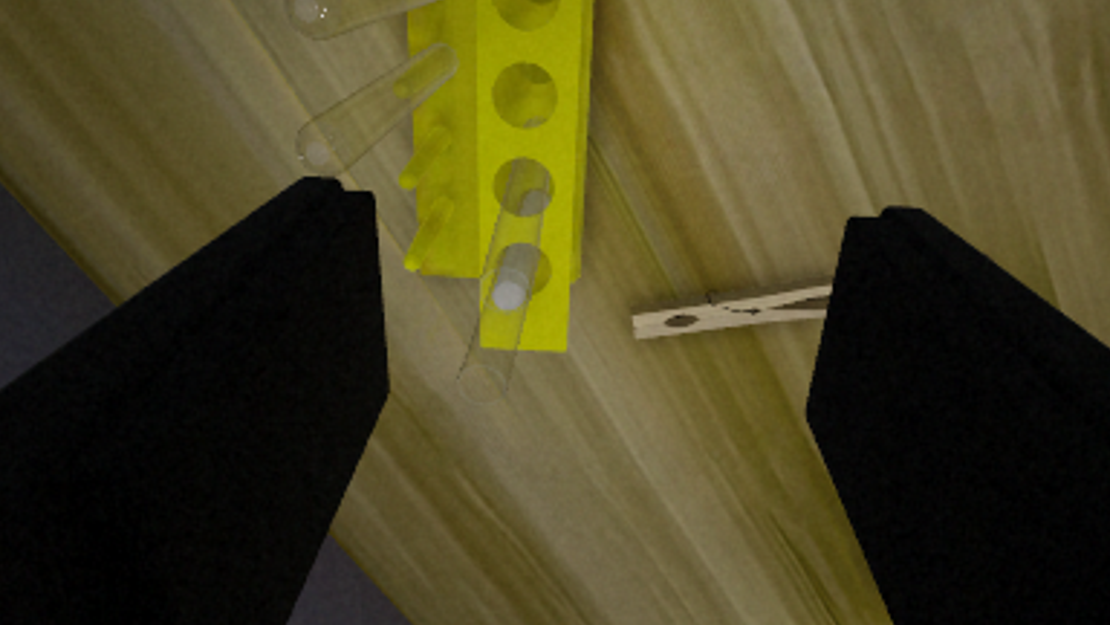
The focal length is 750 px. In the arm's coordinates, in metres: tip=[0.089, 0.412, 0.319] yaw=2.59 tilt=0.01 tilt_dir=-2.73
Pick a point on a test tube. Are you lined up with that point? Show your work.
Test tube: at (487, 354)
Going straight down, the gripper lands at: (594, 20)
Offset right in the image ≈ -0.028 m
Offset up in the image ≈ -0.079 m
Image right, in the arm's axes = (cos(yaw), sin(yaw)) = (cos(2.59), sin(2.59)) = (-0.852, 0.524)
Image up, in the arm's axes = (-sin(yaw), cos(yaw)) = (-0.524, -0.852)
Move = offset right · image right + offset up · image up = -0.028 · (-0.852, 0.524) + (-0.079) · (-0.524, -0.852) = (0.065, 0.053) m
Goal = tip + move = (0.089, 0.412) + (0.065, 0.053) = (0.154, 0.465) m
Length of the move = √(0.065² + 0.053²) = 0.084 m
Lined up (within 0.02 m)? 0.084 ≥ 0.02, so no
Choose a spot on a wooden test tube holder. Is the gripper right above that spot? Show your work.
Wooden test tube holder: at (761, 299)
Going straight down, the gripper lands at: (594, 20)
Offset right in the image ≈ 0.089 m
Offset up in the image ≈ -0.122 m
Image right, in the arm's axes = (cos(yaw), sin(yaw)) = (cos(2.59), sin(2.59)) = (-0.852, 0.524)
Image up, in the arm's axes = (-sin(yaw), cos(yaw)) = (-0.524, -0.852)
Move = offset right · image right + offset up · image up = 0.089 · (-0.852, 0.524) + (-0.122) · (-0.524, -0.852) = (-0.012, 0.151) m
Goal = tip + move = (0.089, 0.412) + (-0.012, 0.151) = (0.077, 0.563) m
Length of the move = √((-0.012)² + 0.151²) = 0.151 m
Lined up (within 0.02 m)? 0.151 ≥ 0.02, so no
